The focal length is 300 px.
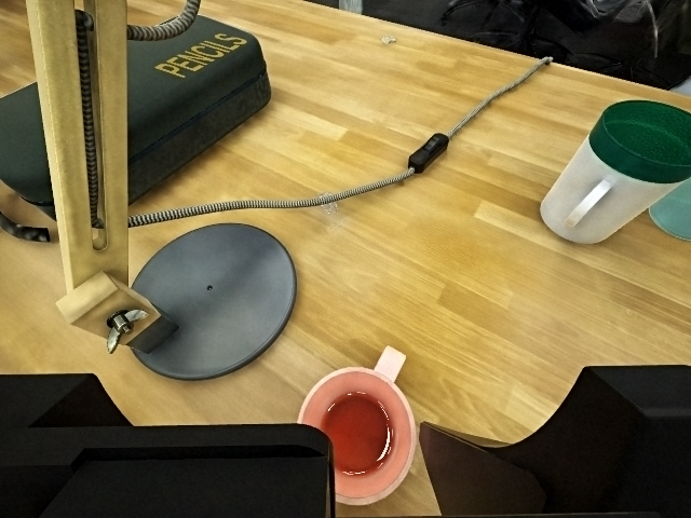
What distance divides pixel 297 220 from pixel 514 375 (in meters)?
0.235

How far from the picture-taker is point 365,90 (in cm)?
43.1

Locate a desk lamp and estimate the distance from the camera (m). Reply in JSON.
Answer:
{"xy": [180, 334], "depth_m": 0.246}

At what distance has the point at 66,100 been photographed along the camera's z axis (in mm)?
133

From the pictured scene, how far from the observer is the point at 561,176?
0.275 meters

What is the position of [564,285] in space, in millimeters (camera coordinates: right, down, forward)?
(193, 23, 267)

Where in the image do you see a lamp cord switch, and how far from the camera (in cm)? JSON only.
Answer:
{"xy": [431, 147], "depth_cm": 33.6}

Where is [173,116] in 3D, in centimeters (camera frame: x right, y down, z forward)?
(-17.9, -14.8, 31.4)

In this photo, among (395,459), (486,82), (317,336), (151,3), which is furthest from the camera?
(151,3)

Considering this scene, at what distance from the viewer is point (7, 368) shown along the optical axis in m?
0.246

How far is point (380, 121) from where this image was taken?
15.50 inches

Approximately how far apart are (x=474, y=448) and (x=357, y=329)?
0.167 meters

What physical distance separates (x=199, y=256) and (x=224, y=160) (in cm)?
14.3

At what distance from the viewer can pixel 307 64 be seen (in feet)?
1.548

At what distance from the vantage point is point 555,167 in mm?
341

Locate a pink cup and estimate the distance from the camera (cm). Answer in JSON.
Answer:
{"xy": [369, 467], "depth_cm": 19.0}

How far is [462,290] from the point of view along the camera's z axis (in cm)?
26.8

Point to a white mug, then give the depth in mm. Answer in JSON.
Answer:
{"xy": [613, 193], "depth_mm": 234}

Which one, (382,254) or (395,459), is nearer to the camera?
(395,459)

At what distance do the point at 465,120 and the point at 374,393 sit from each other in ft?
1.120

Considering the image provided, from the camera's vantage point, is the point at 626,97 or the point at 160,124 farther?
the point at 626,97
